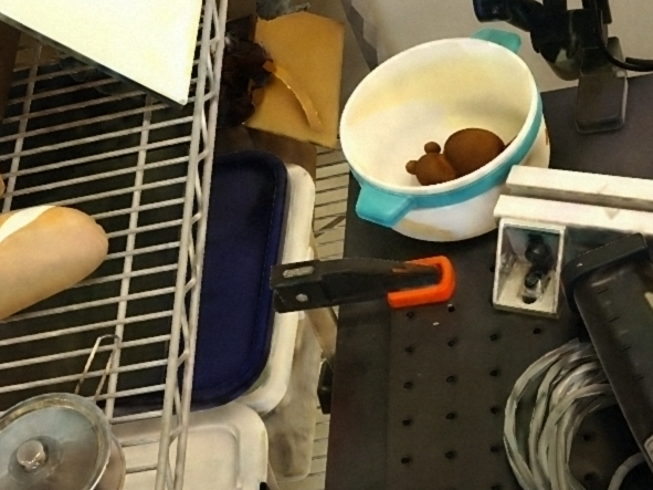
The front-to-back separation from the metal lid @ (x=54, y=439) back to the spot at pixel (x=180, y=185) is 0.71 metres.
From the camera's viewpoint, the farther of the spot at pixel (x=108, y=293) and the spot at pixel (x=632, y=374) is the spot at pixel (x=108, y=293).
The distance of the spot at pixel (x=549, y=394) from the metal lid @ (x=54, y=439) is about 0.31 metres.
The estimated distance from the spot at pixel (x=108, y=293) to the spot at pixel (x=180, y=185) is 0.14 metres.
